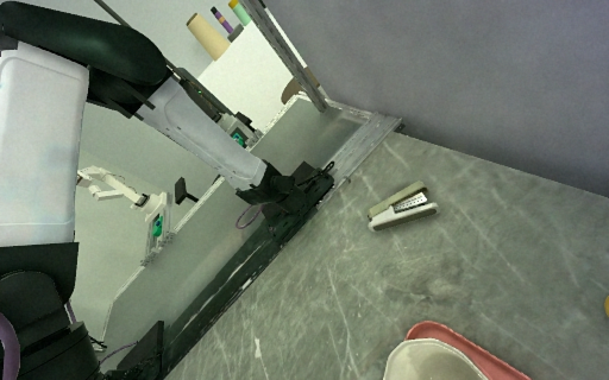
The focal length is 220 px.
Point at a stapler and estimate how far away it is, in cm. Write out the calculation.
Position in the image: (409, 206)
Edge pixels: (396, 193), (405, 223)
Apparent size = sqrt((405 - 396)^2 + (223 - 193)^2) = 31 px
Physical size: about 5.1 cm
Depth = focal length * physical size / apparent size = 220 * 5.1 / 31 = 36.2 cm
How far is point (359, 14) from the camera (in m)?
0.338
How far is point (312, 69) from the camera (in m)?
0.635
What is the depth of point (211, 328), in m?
0.503
